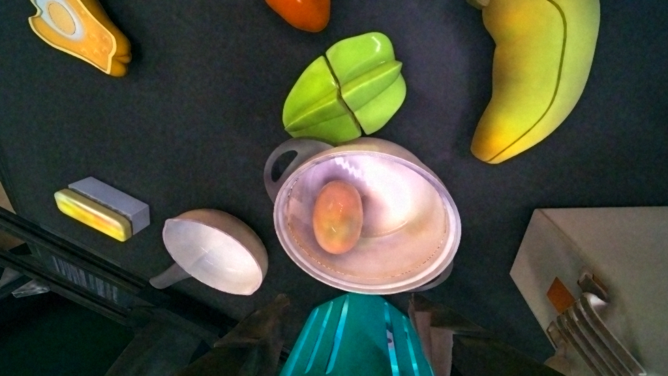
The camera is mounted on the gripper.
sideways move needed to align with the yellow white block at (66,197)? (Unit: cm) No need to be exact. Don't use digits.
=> left by twenty-nine centimetres
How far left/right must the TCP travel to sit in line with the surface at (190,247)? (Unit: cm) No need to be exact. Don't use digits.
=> left by eighteen centimetres
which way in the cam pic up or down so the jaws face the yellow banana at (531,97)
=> up
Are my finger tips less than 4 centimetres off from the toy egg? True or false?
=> false
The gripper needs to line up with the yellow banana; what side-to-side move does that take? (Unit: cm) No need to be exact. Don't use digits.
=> right by nine centimetres
